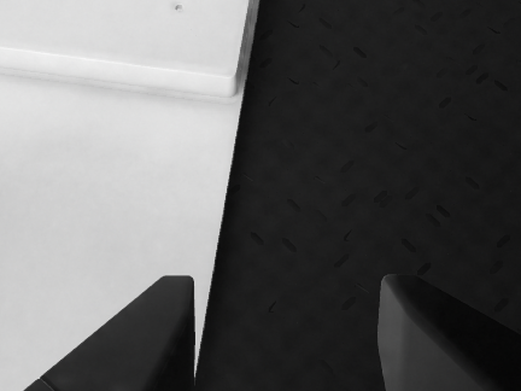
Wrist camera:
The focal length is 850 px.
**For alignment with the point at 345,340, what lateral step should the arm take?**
Right by 2.9 centimetres.

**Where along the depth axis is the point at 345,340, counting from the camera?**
Approx. 25.3 centimetres.

